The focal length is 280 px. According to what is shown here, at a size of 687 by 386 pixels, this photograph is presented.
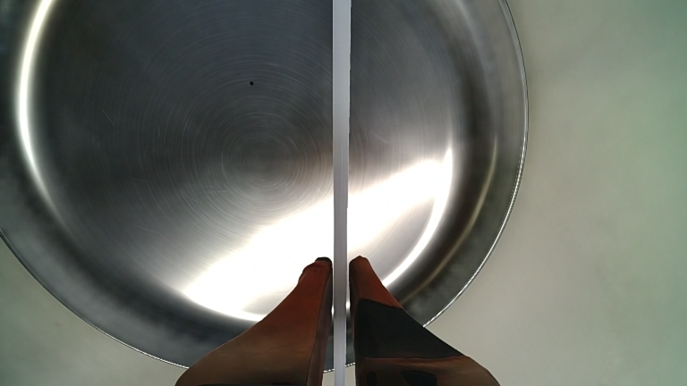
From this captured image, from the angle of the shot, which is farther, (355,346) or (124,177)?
(124,177)

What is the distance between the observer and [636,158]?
159mm

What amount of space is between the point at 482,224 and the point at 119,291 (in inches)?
8.31

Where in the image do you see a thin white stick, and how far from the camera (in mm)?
(339, 10), 76 mm

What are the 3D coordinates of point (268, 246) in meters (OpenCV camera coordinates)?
(-0.044, 0.031, 0.167)

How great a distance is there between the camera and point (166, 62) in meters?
0.136

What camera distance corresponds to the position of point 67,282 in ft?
0.505

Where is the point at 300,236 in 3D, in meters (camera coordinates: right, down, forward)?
(-0.025, 0.025, 0.166)

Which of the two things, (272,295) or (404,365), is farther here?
(272,295)

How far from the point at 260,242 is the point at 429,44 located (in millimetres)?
138

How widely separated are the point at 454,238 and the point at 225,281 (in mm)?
139

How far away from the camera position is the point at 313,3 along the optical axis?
0.130 m

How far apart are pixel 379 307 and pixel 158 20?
6.12 inches

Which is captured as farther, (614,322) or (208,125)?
(614,322)

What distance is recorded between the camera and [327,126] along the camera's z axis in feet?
0.482

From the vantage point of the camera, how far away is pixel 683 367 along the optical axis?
20.9cm

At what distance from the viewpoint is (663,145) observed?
0.157 meters

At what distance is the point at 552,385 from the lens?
0.210 metres
